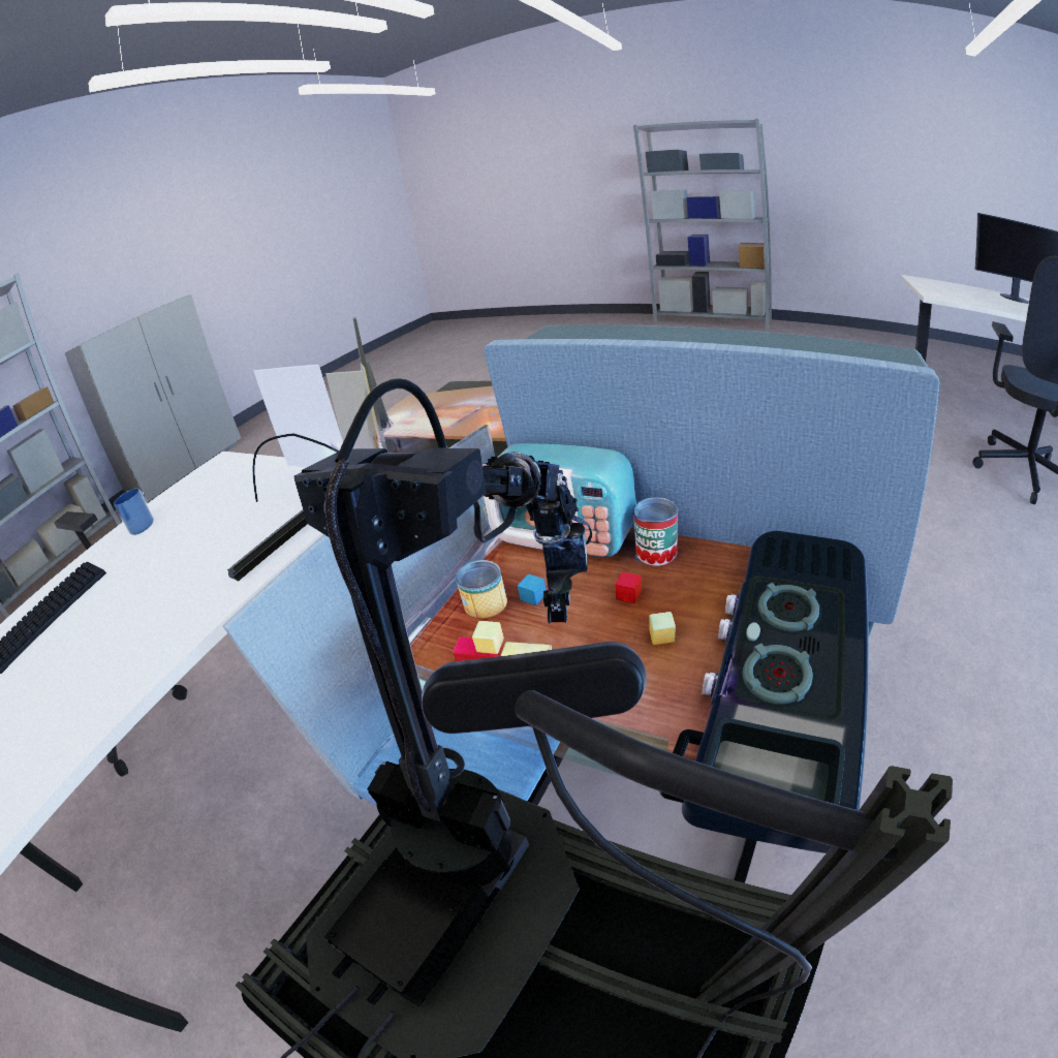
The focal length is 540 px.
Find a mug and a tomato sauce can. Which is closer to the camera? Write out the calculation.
Mug: at (132, 507), depth ≈ 109.3 cm
Tomato sauce can: at (649, 514), depth ≈ 80.1 cm
Depths: 80.1 < 109.3
Closer: tomato sauce can
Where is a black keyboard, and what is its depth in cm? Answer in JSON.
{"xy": [70, 595], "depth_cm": 91.4}
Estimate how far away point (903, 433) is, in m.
0.597
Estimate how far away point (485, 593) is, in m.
0.747
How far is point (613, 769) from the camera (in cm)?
14.9
